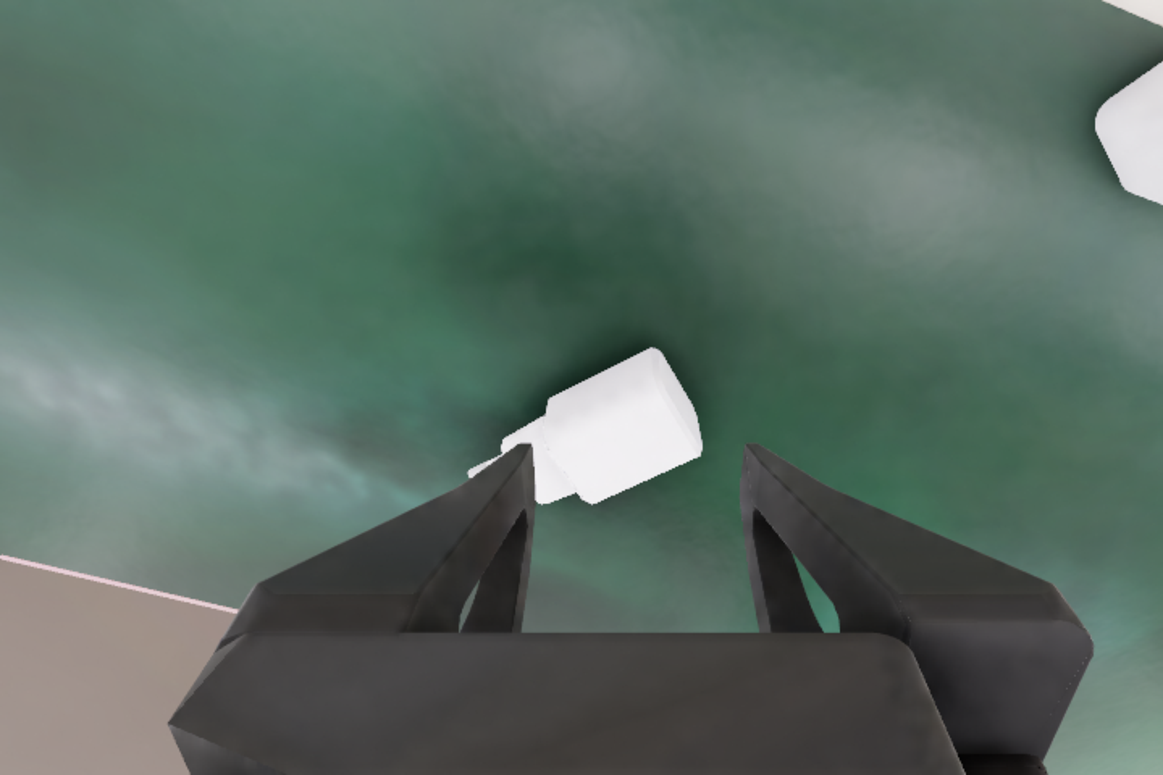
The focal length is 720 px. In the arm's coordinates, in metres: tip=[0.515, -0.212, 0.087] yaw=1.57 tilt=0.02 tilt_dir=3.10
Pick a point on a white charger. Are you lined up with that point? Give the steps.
White charger: at (640, 402)
Going straight down, the gripper lands at: (630, 270)
Offset right in the picture ≈ 0.003 m
Offset up in the picture ≈ -0.036 m
Picture right, in the arm's axes = (cos(yaw), sin(yaw)) = (cos(1.57), sin(1.57)) = (0.001, 1.000)
Picture up, in the arm's axes = (-sin(yaw), cos(yaw)) = (-1.000, 0.001)
Move = offset right × picture right + offset up × picture up = 0.003 × (0.001, 1.000) + (-0.036) × (-1.000, 0.001) = (0.036, 0.003) m
New position = tip + move = (0.515, -0.212) + (0.036, 0.003) = (0.551, -0.209) m
Distance to move = √(0.036² + 0.003²) = 0.036 m
Lined up (within 0.02 m)? 0.036 ≥ 0.02, so no
